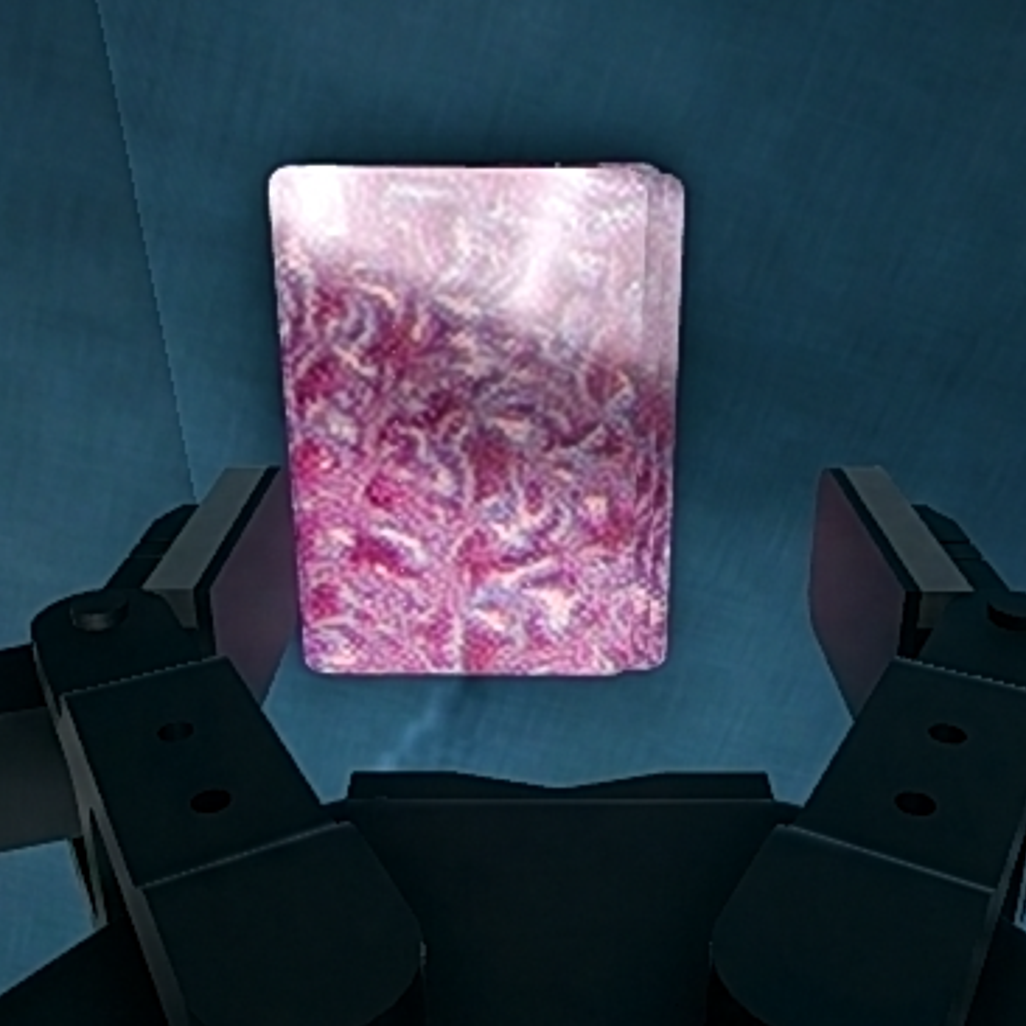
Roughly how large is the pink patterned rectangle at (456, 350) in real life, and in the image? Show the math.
Actual size ≈ 8.5 cm
Edges: (453, 672), (458, 168)
Size in the image = sqrt((458 - 453)^2 + (672 - 168)^2) = 504 px
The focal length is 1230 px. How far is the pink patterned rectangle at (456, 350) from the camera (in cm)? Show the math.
Depth = focal length * actual size / size in the image = 1230 * 8.5 / 504 = 20.7 cm
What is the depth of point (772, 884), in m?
0.066
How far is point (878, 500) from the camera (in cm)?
13.9
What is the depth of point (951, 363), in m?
0.201
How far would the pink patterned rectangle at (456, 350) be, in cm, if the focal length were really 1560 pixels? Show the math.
Depth = focal length * actual size / size in the image = 1560 * 8.5 / 504 = 26.3 cm
